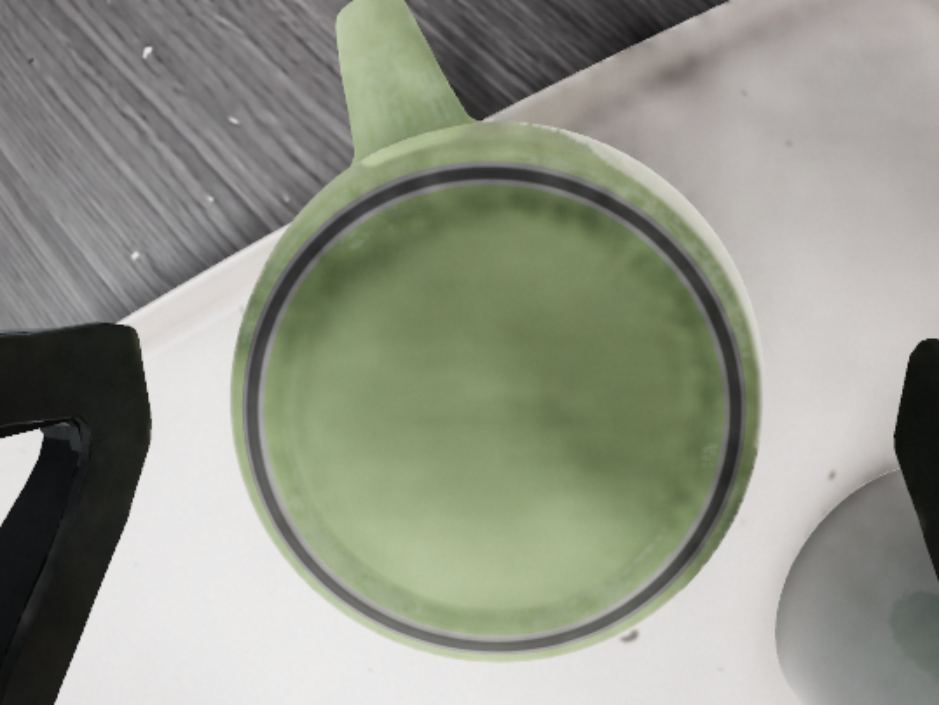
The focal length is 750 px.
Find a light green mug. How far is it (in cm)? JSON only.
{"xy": [548, 367], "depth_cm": 7.8}
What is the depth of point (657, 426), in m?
0.077
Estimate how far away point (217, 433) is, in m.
0.178
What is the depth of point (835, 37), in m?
0.186
